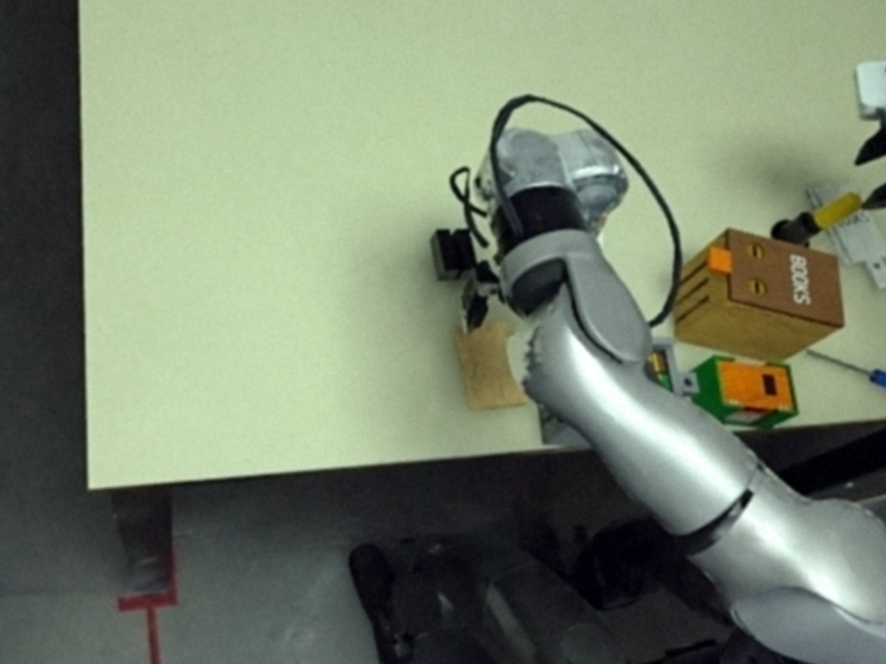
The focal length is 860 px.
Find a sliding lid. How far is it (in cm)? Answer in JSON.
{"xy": [858, 232], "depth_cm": 94.8}
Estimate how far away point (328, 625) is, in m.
1.404
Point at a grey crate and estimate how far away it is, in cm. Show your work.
Position in the image: (688, 388)
Edge pixels: (659, 336), (690, 397)
Size in pixels = sqrt((690 - 659)^2 + (397 - 336)^2) = 68 px
True size ≈ 6.0 cm
Depth = focal length * true size / size in pixels = 860 * 6.0 / 68 = 75.9 cm
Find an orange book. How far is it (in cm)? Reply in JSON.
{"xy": [760, 393], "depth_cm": 78.7}
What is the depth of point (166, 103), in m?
0.816
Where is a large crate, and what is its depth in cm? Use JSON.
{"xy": [780, 315], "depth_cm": 77.2}
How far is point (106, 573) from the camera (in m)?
1.357
